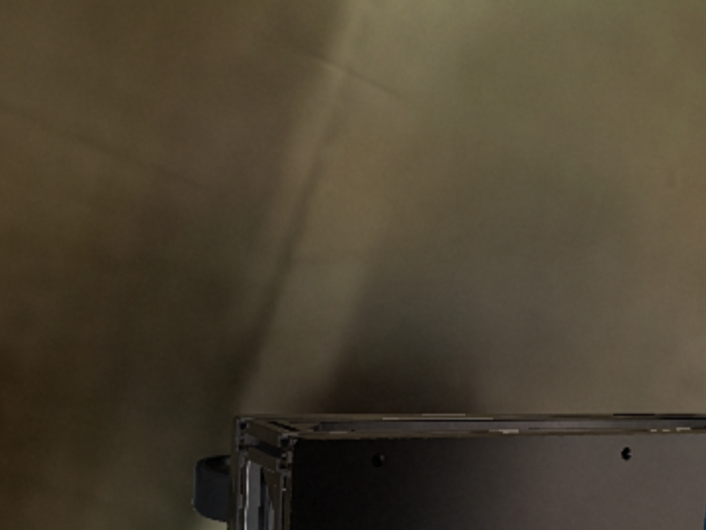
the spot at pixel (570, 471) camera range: 72.6 cm
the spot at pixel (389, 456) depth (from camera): 65.5 cm
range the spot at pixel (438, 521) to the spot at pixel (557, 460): 11.0 cm
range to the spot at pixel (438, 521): 67.2 cm
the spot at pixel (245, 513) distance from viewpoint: 70.7 cm
